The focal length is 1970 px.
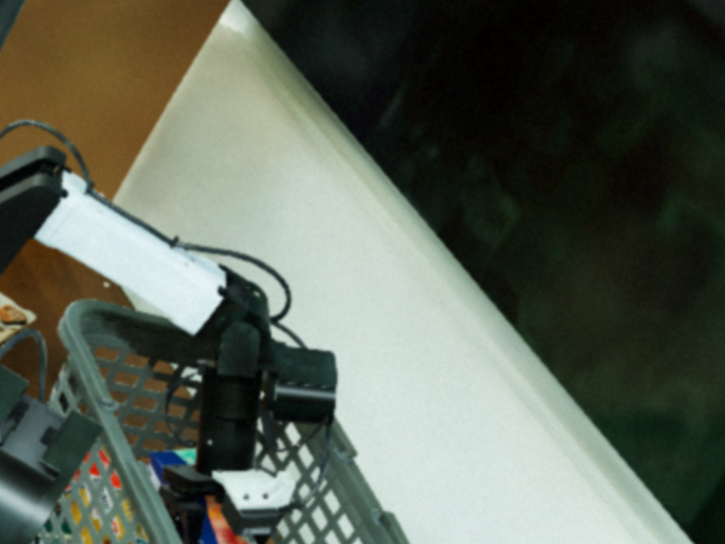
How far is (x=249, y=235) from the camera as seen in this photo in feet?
8.198

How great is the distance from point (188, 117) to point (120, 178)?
0.484ft

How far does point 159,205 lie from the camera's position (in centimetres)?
265.0

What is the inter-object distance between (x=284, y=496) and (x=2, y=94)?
904mm

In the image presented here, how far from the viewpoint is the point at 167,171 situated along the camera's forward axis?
2.649 meters

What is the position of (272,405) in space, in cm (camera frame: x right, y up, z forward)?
(-8.6, -12.9, 189.6)

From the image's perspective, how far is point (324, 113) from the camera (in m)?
2.478

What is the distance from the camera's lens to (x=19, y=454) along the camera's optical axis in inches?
55.84

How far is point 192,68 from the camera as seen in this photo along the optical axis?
2.649 metres

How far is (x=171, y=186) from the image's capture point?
263.7 cm

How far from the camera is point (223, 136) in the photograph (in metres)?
2.573

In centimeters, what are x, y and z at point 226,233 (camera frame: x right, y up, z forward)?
(-17.3, 4.9, 253.3)

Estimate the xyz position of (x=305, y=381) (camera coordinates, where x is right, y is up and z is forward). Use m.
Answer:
(-0.055, -0.105, 1.887)

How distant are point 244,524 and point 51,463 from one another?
1.543 feet

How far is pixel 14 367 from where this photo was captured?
7.719 ft

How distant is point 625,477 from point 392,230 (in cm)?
45.9

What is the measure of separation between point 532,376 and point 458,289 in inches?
6.40

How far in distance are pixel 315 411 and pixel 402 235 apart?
475 mm
